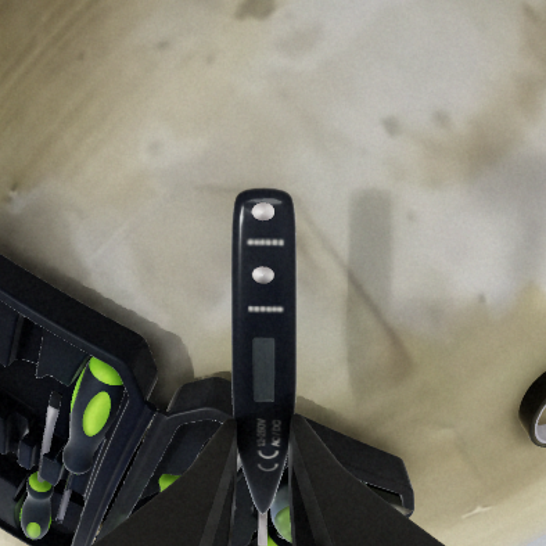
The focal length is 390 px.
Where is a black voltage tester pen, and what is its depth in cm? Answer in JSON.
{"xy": [263, 406], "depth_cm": 10.2}
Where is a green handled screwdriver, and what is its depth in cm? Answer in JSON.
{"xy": [40, 523], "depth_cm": 23.3}
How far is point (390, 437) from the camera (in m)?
0.205
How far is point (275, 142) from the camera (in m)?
0.155
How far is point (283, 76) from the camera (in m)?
0.144
